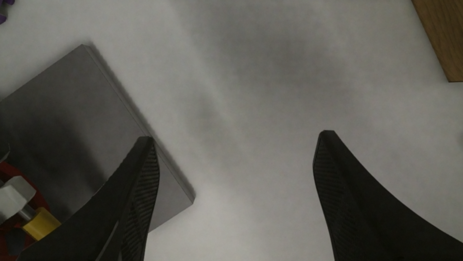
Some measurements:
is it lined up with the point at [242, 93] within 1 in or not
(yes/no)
no

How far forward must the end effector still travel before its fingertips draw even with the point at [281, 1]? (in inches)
approximately 5.0 in

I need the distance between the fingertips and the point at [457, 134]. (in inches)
approximately 7.3 in

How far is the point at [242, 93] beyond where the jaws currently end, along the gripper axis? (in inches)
approximately 3.6 in

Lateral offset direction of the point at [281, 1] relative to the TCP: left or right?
right

